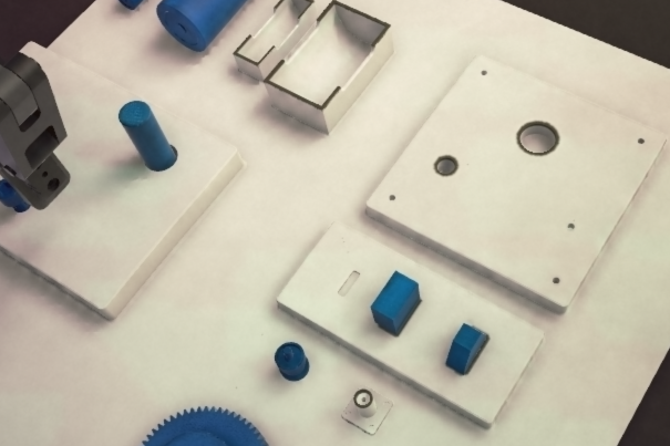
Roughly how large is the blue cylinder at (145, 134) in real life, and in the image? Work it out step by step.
Actual span ~ 4.0 cm
Endpoints: (128, 102), (165, 170)
Span in pixels = sqrt((165 - 128)**2 + (170 - 102)**2) = 77 px
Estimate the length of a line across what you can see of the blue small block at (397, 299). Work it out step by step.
Actual span ~ 2.6 cm
Endpoints: (380, 325), (411, 279)
Span in pixels = sqrt((411 - 380)**2 + (325 - 279)**2) = 55 px
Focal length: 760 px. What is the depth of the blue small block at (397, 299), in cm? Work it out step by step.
Depth = focal length * actual span / span in pixels = 760 * 2.6 / 55 = 35.9 cm
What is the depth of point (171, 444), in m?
0.320
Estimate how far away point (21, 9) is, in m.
0.472
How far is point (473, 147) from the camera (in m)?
0.386
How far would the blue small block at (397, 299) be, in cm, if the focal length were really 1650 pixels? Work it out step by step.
Depth = focal length * actual span / span in pixels = 1650 * 2.6 / 55 = 78.0 cm
